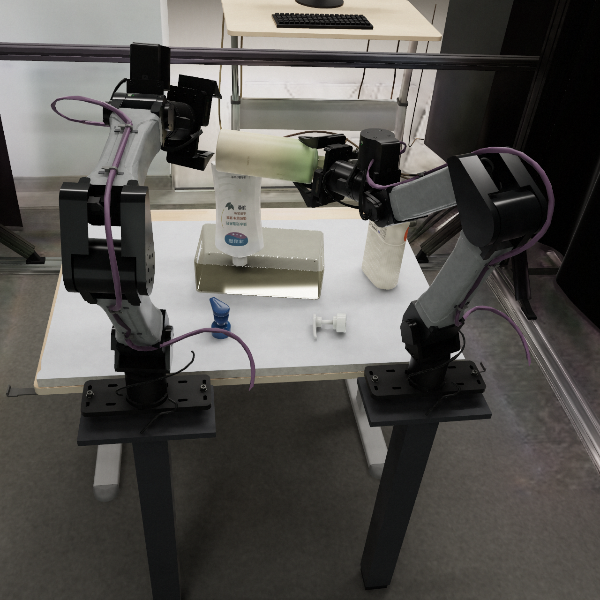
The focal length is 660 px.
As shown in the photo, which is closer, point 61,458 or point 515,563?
point 515,563

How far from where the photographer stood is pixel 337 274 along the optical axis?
141.3 centimetres

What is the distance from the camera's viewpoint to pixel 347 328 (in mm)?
1278

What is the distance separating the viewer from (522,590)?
1.506 meters

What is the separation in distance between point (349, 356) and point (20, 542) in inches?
36.02

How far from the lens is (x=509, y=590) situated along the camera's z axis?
150.4 cm

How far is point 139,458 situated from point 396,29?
195.7 centimetres

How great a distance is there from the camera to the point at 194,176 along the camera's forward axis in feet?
9.586

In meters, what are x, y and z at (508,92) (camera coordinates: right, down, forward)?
(0.813, -0.810, 2.564)

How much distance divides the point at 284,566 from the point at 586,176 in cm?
178.8

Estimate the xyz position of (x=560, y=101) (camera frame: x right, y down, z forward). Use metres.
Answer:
(0.836, -0.638, 2.105)

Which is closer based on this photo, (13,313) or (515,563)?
(515,563)

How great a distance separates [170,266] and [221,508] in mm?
632

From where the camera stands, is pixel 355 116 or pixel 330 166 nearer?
pixel 330 166

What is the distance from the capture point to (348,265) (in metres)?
1.443

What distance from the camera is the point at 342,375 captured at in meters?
1.214

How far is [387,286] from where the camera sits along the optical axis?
137.7cm
